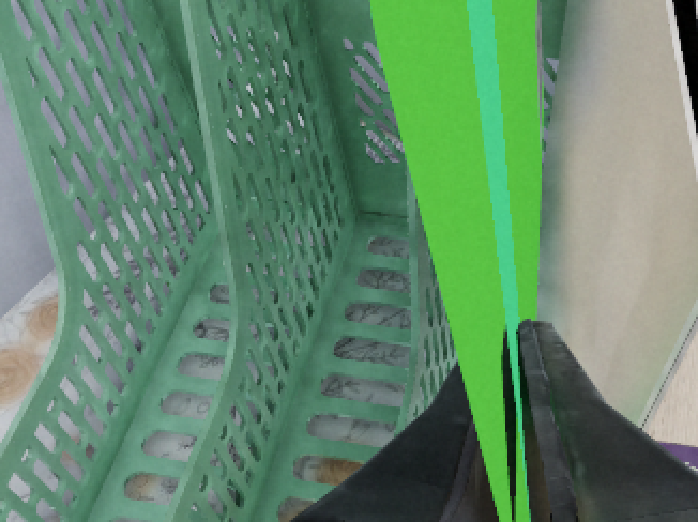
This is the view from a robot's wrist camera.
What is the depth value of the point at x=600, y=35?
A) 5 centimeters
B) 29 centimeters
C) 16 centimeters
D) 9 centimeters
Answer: B) 29 centimeters
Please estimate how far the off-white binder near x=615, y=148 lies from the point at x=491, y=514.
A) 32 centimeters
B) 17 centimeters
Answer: B) 17 centimeters
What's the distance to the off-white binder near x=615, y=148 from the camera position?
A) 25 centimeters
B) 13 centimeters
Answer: A) 25 centimeters
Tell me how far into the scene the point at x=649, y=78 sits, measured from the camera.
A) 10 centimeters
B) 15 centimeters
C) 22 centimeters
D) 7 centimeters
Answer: C) 22 centimeters
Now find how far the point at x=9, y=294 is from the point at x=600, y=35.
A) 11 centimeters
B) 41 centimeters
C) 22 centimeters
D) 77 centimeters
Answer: B) 41 centimeters
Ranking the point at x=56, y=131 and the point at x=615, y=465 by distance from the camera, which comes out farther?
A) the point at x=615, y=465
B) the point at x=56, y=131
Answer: B) the point at x=56, y=131
